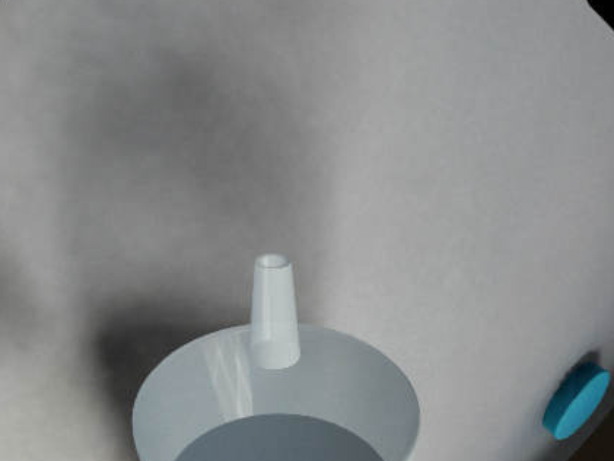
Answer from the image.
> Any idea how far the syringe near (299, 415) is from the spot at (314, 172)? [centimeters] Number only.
6.5
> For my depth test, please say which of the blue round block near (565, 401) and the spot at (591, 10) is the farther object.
blue round block near (565, 401)
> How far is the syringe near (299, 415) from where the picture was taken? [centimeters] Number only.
8.6
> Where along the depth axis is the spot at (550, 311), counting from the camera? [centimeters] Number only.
20.5
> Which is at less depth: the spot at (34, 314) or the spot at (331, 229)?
spot at (34, 314)
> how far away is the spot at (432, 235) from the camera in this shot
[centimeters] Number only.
15.2
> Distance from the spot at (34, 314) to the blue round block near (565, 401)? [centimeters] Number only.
27.6
